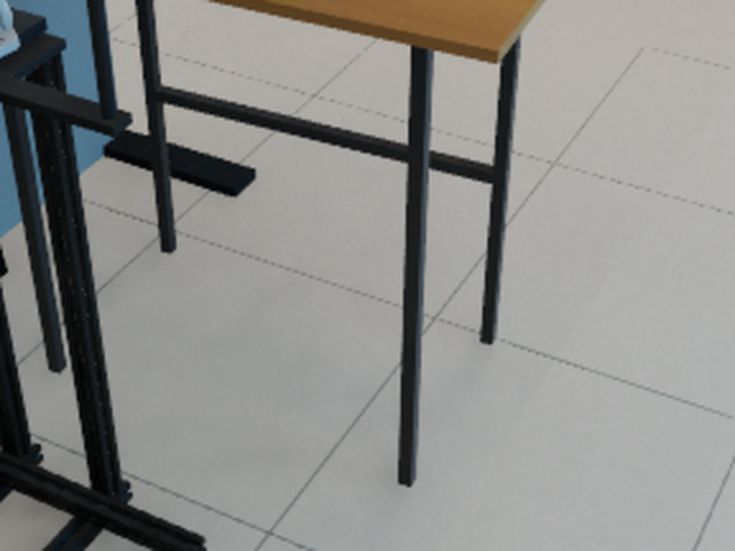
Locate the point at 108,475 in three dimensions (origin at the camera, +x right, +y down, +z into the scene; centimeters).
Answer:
(-33.2, 25.7, 179.1)

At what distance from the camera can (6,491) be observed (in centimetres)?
186.2

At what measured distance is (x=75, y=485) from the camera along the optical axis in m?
1.802

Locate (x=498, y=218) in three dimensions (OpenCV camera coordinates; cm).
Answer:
(18.7, -8.2, 197.5)

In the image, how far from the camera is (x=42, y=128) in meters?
1.485

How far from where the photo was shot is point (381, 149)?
6.534ft

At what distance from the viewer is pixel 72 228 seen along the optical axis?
5.097 feet

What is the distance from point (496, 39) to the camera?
1.343m

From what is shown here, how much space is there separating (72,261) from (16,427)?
0.363 metres

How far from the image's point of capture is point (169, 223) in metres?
2.262

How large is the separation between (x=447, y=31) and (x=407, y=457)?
69.3 centimetres

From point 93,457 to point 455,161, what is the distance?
0.639 meters

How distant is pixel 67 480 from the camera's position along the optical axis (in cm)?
180.9

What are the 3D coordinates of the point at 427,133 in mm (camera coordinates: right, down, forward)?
(67, -158, 1550)

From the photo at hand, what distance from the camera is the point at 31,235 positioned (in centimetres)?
190.9
